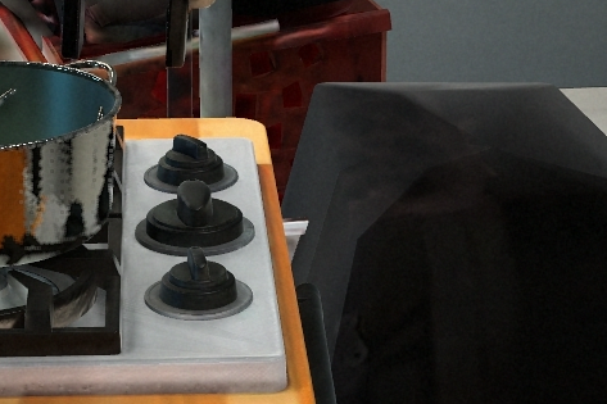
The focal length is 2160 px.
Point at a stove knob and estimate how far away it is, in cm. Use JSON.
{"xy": [196, 158], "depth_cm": 114.0}
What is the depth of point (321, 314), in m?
1.18
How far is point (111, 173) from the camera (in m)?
1.01
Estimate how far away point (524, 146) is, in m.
1.77
